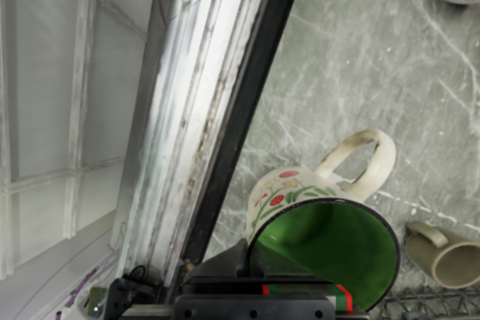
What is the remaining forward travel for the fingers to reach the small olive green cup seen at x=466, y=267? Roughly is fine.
9 cm

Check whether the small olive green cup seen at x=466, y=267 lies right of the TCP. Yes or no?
yes

